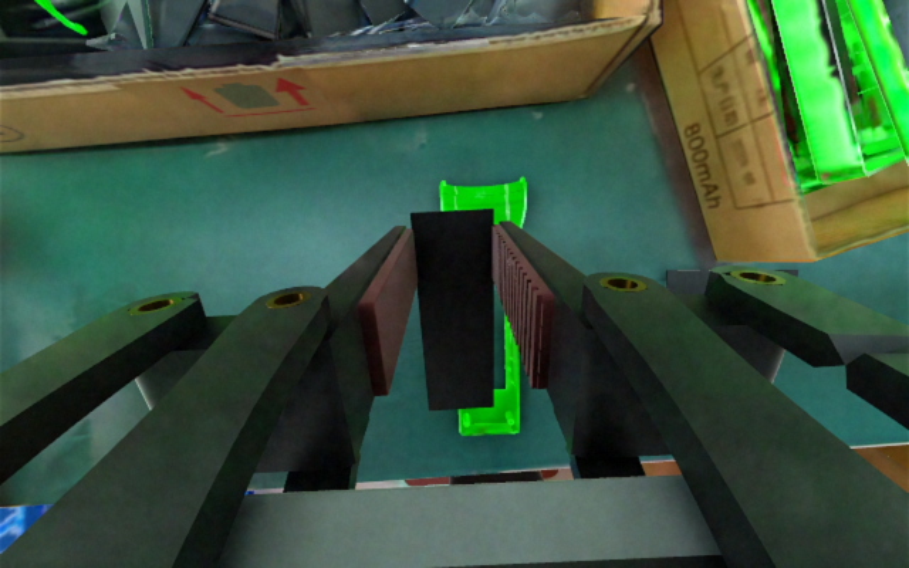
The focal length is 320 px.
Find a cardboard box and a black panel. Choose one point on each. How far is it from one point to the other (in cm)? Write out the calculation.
Cardboard box: pixel (428, 84), depth ≈ 17.6 cm
Black panel: pixel (453, 290), depth ≈ 12.9 cm
Difference in the image plane ≈ 11.4 cm
Depth difference = 17.6 - 12.9 = 4.7 cm
Straight-line distance = √(difference in the image plane² + depth difference²) = √(11.4² + 4.7²) = 12.3 cm
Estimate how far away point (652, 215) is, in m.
0.224
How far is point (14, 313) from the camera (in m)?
0.222
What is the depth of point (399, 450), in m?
0.234
